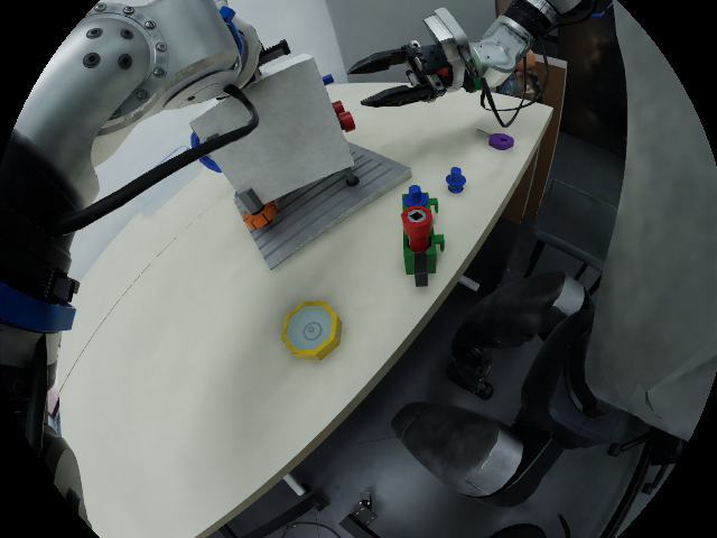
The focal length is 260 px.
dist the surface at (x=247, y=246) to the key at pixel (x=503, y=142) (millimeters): 379
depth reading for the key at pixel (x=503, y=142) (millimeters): 298
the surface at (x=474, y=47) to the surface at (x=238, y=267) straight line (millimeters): 381
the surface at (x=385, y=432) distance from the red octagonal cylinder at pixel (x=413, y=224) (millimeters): 840
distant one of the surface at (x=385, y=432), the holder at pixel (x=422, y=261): surface at (x=385, y=432)
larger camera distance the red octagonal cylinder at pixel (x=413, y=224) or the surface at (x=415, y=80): surface at (x=415, y=80)
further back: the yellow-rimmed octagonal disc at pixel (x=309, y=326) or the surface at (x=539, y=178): surface at (x=539, y=178)
